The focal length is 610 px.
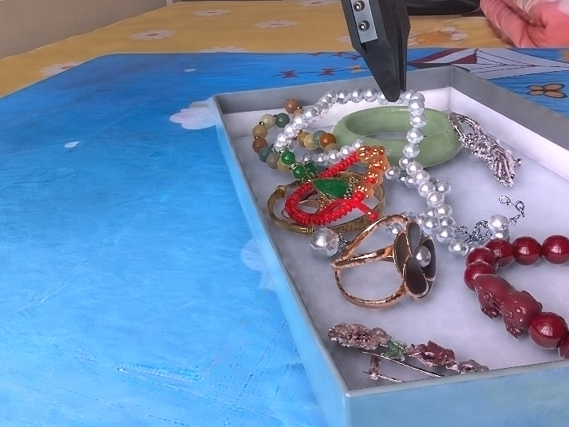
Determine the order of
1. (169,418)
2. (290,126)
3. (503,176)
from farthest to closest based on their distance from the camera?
(503,176) > (290,126) > (169,418)

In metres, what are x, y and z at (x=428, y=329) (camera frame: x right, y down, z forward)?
(0.053, 0.043, 0.234)

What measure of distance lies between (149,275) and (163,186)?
10.4 cm

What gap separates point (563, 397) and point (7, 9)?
1704 millimetres

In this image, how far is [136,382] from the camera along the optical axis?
0.709 feet

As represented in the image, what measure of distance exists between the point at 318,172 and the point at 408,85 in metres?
0.14

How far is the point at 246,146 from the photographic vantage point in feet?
1.38

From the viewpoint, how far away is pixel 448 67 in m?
0.45

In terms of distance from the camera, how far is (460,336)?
0.23 m

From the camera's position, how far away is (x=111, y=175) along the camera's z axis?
0.39 metres

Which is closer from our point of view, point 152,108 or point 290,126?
point 290,126

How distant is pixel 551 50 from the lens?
0.60 meters

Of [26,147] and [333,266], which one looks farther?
[26,147]

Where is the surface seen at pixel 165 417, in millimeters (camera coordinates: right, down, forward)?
(-40, 68, 201)

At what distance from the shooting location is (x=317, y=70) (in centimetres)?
60.2

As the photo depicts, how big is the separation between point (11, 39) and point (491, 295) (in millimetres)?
1650

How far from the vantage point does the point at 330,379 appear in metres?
0.17

